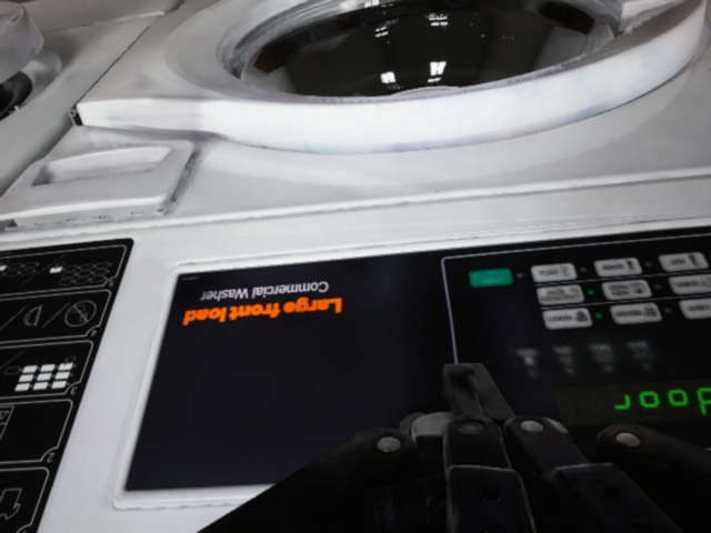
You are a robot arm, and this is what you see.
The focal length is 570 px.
> What's the distance to the heavy button seen at x=580, y=319 from the camera position?
~0.296 m.
> What's the distance to the washer control panel seen at x=249, y=344 from the camera position?
~0.316 m.
> What's the distance to the point at x=497, y=324 from the camera position?
~0.302 m.
> What's the distance to the detergent drawer seen at x=147, y=187 from the camera position?
~0.409 m.
> What's the distance to the perm press button seen at x=612, y=292 from the camera position?
~0.304 m.
> What's the distance to the cold button seen at x=537, y=273 from the camera position?
~0.318 m.
> What depth does the camera see the start button seen at x=502, y=273 at?
~0.322 m.
> In three-dimensional space, how far apart are the washer control panel seen at x=249, y=344 and the cold button seen at x=537, y=273?
~0.164 m.
